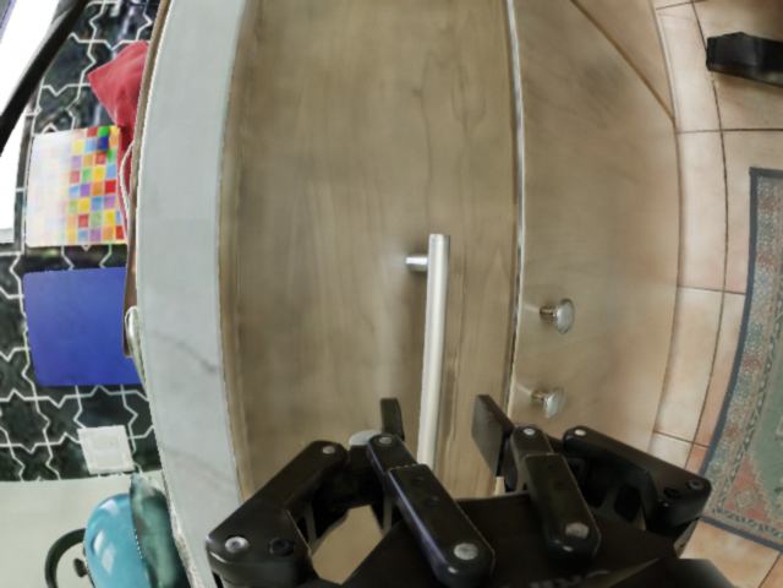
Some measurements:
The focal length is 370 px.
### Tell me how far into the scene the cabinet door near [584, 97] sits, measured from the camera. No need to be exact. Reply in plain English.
The cabinet door near [584, 97] appears at a camera distance of 33 cm.

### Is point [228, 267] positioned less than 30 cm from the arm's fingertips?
yes

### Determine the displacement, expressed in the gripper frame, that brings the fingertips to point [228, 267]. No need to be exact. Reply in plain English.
The TCP reaches point [228, 267] after a tool-frame translation of 10 cm left, 7 cm up and 3 cm forward.

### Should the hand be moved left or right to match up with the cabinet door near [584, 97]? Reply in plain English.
The cabinet door near [584, 97] lies to the gripper's right.

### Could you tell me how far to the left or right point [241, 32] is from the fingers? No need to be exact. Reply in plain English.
The side offset from the fingertips to point [241, 32] works out to 10 cm left.

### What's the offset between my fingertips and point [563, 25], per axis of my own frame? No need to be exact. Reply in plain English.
Measured from the fingertips in the gripper frame, point [563, 25] lies 18 cm right, 33 cm up and 16 cm forward.

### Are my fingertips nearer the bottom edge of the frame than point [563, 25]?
Yes.

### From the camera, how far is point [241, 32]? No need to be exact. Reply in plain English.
The depth of point [241, 32] is 16 cm.

